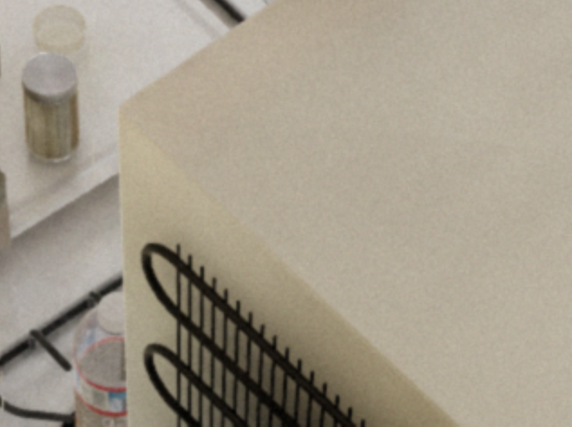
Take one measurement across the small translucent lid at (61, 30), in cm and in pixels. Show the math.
True span ≈ 4.3 cm
Edges: (32, 30), (84, 30)
Apparent span = 84 - 32 = 52 px
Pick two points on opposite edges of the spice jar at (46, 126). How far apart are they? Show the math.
True span ≈ 4.3 cm
Edges: (25, 127), (79, 125)
Apparent span = √((79 - 25)² + (127 - 125)²) = 54 px
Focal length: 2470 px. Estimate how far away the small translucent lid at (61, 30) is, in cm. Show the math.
Depth = focal length × true span / apparent span = 2470 × 4.3 / 52 = 204.2 cm
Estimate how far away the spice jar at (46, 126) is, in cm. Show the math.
Depth = focal length × true span / apparent span = 2470 × 4.3 / 54 = 196.7 cm
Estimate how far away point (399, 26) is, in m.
1.254
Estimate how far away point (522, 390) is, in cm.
112.8
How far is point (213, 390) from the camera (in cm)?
131.3
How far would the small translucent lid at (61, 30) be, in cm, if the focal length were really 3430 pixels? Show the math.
Depth = focal length × true span / apparent span = 3430 × 4.3 / 52 = 283.6 cm
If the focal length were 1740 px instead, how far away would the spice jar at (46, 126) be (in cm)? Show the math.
Depth = focal length × true span / apparent span = 1740 × 4.3 / 54 = 138.6 cm
